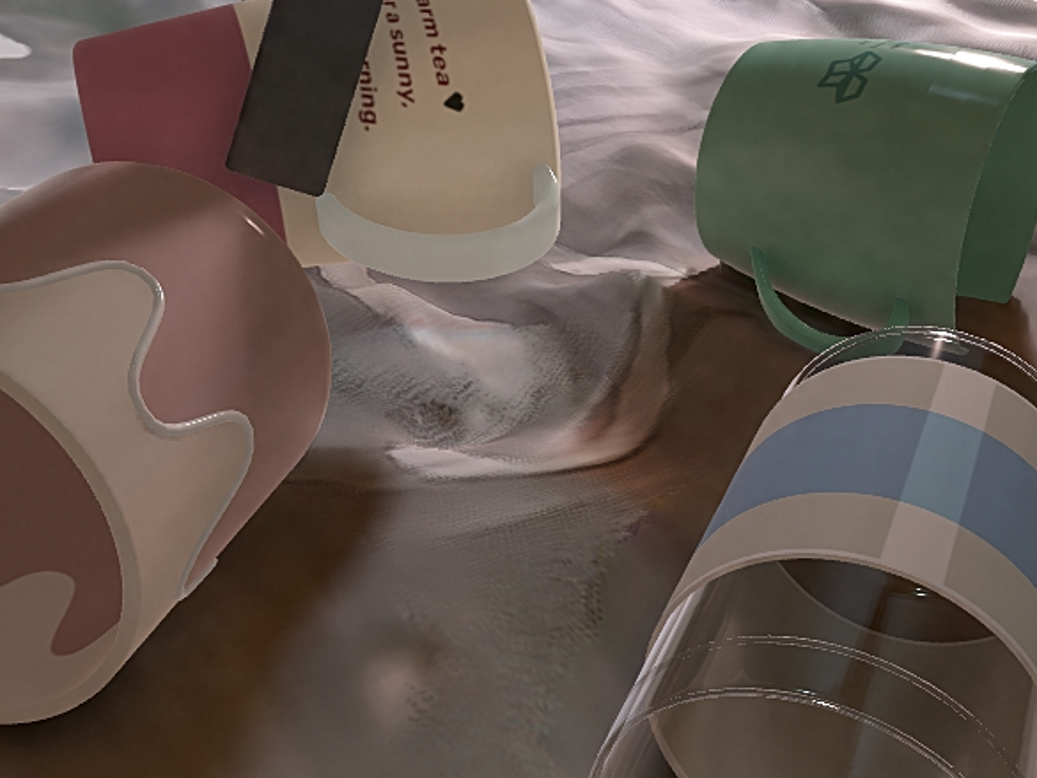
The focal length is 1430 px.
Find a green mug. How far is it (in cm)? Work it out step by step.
Location: (846, 217)
Opposite edges: (857, 324), (886, 38)
Size in pixels = √((886 - 857)² + (324 - 38)²) = 287 px
Actual size ≈ 8.6 cm
Depth = focal length · actual size / size in pixels = 1430 · 8.6 / 287 = 42.9 cm
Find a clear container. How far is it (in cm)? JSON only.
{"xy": [851, 670], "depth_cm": 21.8}
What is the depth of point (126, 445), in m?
0.24
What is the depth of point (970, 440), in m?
0.28
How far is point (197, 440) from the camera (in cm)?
25.9
